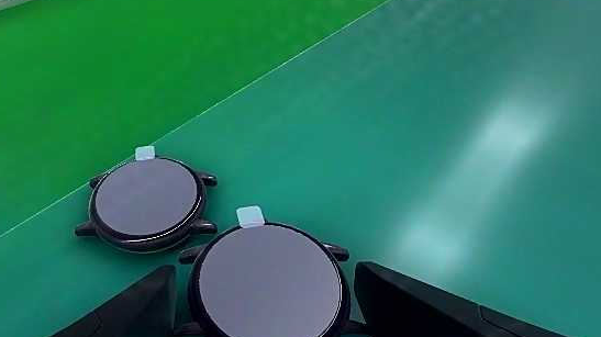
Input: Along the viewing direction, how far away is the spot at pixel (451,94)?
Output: I'd estimate 22.5 cm.
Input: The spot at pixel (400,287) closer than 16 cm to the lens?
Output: yes
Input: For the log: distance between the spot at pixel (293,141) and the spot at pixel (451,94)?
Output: Somewhere around 9.8 cm.
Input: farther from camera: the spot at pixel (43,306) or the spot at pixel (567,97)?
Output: Farther: the spot at pixel (567,97)
